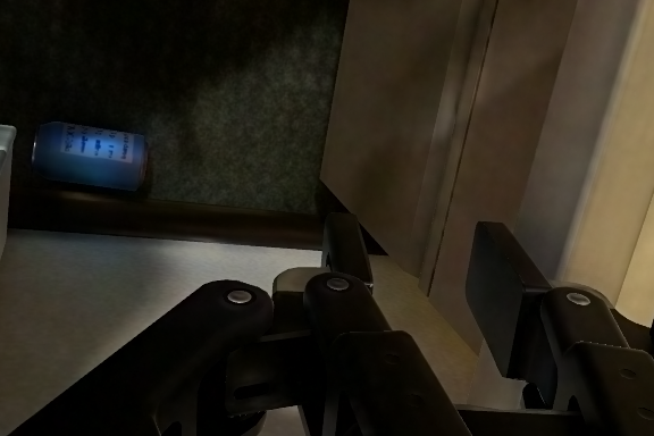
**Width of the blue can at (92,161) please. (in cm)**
approximately 6.4 cm

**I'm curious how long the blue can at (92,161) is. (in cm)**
approximately 12.1 cm

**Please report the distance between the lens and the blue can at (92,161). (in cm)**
approximately 75.1 cm

